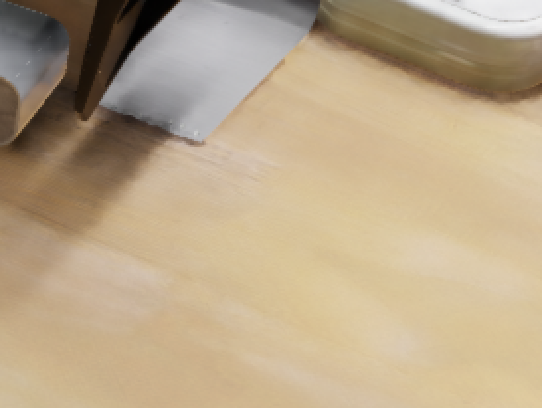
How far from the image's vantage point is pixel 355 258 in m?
1.53

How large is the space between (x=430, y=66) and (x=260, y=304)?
0.498 ft

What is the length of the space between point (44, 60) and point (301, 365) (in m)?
0.15

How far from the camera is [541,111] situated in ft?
5.30

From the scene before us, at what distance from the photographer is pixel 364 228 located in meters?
1.54

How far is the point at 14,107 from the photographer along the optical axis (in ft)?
5.06

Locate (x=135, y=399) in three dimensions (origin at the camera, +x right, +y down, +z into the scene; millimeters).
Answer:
(-41, 60, 1455)

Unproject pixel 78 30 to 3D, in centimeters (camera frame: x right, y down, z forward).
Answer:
(-6.5, -5.9, 161.4)

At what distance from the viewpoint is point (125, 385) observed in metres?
1.46

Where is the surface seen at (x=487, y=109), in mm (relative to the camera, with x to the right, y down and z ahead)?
(73, -32, 1611)

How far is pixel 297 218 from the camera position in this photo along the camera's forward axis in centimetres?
154.4

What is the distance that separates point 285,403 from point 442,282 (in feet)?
0.29

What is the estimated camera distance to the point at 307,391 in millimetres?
1471

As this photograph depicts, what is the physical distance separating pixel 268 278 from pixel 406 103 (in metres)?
0.12

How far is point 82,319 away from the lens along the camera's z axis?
1.48 m

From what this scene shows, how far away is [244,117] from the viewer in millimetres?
1586

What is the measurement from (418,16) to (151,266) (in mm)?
158
